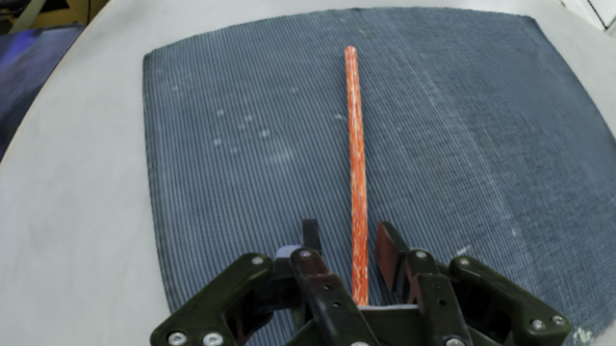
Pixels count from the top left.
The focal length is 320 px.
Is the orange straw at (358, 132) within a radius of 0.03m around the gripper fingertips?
No.
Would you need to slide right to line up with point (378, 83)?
Yes.
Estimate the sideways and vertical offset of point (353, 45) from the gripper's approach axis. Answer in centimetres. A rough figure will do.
Aligning the claw with point (353, 45) in the end effector's frame takes 2cm to the right and 11cm up.
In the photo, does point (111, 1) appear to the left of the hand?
Yes.
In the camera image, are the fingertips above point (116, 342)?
Yes.
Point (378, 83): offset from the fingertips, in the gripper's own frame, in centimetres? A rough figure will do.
In the end effector's own frame, reaching point (378, 83) takes a move of 3cm to the right, 8cm up and 8cm forward.
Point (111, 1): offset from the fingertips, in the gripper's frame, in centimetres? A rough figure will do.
You'd move 23cm to the left, 20cm up and 18cm forward.
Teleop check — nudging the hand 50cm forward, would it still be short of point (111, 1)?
No.
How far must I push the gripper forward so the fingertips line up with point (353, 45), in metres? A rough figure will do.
Around 0.11m to go.
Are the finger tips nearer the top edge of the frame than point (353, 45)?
No.
